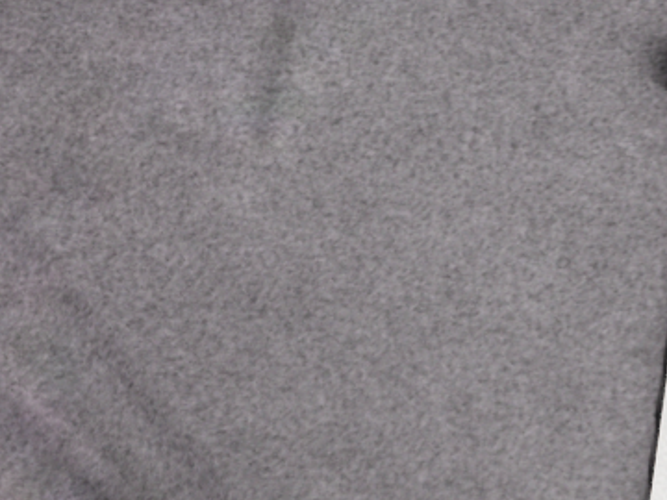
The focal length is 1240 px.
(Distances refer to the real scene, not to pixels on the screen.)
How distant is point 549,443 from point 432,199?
8.1 centimetres

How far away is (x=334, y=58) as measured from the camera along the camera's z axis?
398 mm

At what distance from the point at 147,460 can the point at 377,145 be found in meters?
0.12

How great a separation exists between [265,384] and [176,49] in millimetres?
121

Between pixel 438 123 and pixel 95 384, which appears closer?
pixel 95 384

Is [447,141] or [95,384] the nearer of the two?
[95,384]

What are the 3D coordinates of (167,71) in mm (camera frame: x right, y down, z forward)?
(-54, -58, 398)

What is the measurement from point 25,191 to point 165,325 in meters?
0.07

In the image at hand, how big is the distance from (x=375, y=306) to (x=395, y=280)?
0.40 inches

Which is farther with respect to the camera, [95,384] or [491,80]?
[491,80]

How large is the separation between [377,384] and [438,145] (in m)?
0.08

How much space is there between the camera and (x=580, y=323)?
1.163 feet

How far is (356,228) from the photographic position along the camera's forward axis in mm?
370

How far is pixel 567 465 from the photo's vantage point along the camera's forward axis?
0.34 m

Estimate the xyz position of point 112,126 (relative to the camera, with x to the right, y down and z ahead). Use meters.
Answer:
(-0.070, -0.039, 0.389)

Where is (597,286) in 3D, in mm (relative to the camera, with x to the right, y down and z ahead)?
(75, 10, 359)

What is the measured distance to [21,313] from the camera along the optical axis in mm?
361

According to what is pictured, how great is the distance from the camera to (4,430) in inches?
13.55

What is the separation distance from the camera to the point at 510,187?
375mm

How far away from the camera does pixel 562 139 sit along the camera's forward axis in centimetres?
38.2

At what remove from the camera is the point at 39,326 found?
35.9cm
